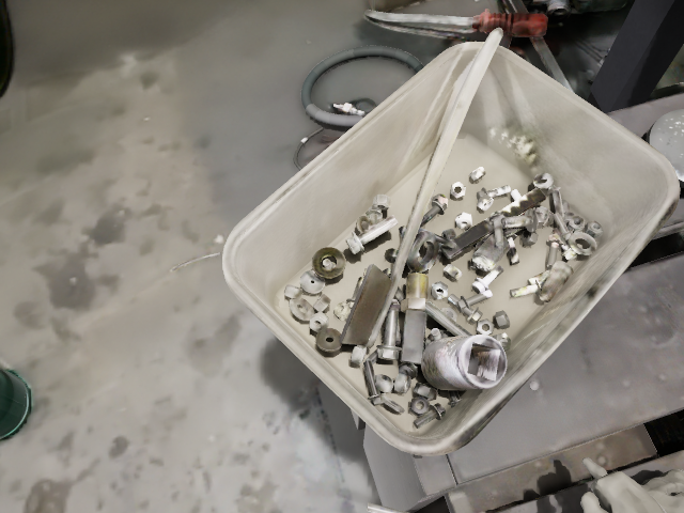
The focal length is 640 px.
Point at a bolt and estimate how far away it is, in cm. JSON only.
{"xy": [530, 221], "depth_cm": 32.2}
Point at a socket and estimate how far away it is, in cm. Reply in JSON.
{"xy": [441, 355], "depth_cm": 27.1}
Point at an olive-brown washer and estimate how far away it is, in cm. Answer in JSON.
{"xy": [332, 274], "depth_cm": 31.7}
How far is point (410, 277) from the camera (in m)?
0.308
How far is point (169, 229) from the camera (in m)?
0.720
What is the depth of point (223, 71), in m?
0.816
